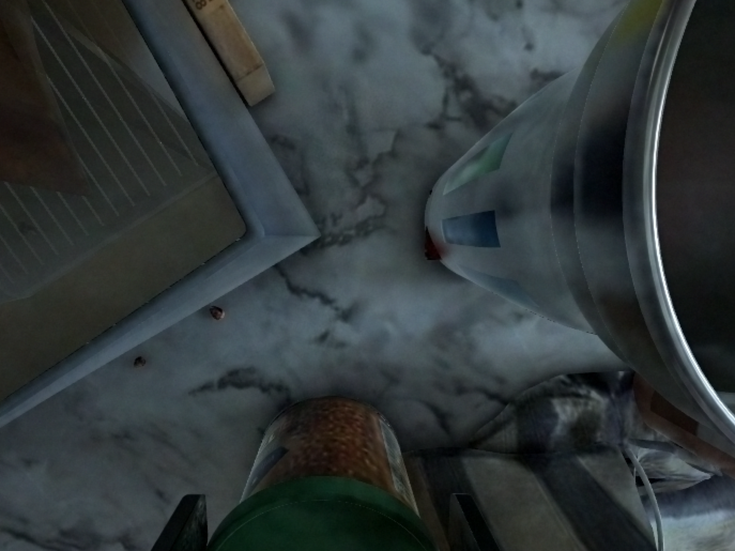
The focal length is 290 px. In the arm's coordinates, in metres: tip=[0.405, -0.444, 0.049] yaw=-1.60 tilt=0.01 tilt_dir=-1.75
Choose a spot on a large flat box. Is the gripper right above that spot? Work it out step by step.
Large flat box: pixel (8, 379)
Where the gripper would land: (329, 434)
Error right in the image ≈ -0.181 m
Error up in the image ≈ 0.019 m
Image right, in the arm's axes = (cos(yaw), sin(yaw)) = (cos(-1.60), sin(-1.60)) = (-0.029, -1.000)
Image up, in the arm's axes = (-sin(yaw), cos(yaw)) = (1.000, -0.029)
Move = error right × image right + error up × image up = -0.181 × (-0.029, -1.000) + 0.019 × (1.000, -0.029) = (0.024, 0.180) m
Goal = tip + move = (0.405, -0.444) + (0.024, 0.180) = (0.429, -0.264) m
Distance to move = √(0.024² + 0.180²) = 0.182 m
Lined up (within 0.02 m)? 0.182 ≥ 0.02, so no
